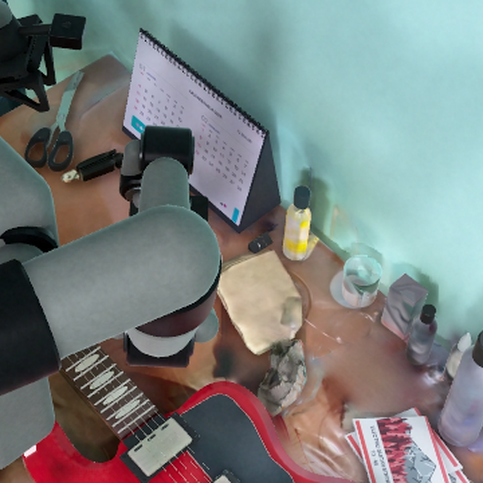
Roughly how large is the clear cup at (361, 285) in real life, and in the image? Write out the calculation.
True size ≈ 6.9 cm
Edges: (360, 306), (363, 255)
Size in the image = √((363 − 360)² + (306 − 255)²) = 51 px
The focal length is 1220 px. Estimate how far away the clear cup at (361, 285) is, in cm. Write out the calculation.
Distance from the camera = focal length × true size ÷ size in the image = 1220 × 6.9 ÷ 51 = 165.1 cm
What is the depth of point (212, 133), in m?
1.646
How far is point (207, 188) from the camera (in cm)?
170.4
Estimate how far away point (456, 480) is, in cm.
148.9
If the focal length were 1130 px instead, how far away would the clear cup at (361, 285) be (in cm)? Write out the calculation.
Distance from the camera = focal length × true size ÷ size in the image = 1130 × 6.9 ÷ 51 = 152.9 cm
